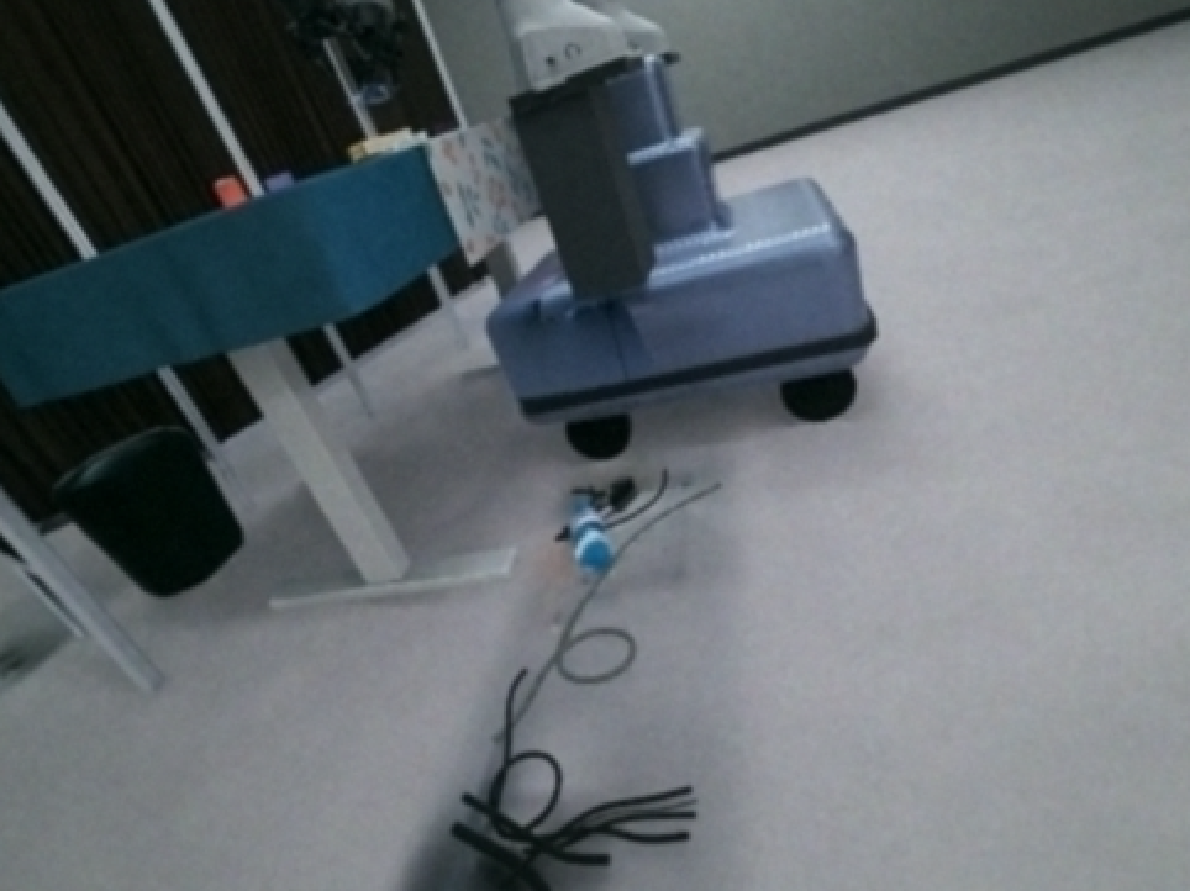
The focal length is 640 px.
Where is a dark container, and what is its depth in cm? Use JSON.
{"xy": [164, 529], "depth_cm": 145.8}
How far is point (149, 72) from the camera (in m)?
1.689
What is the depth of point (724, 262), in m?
1.160
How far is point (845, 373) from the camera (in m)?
1.260
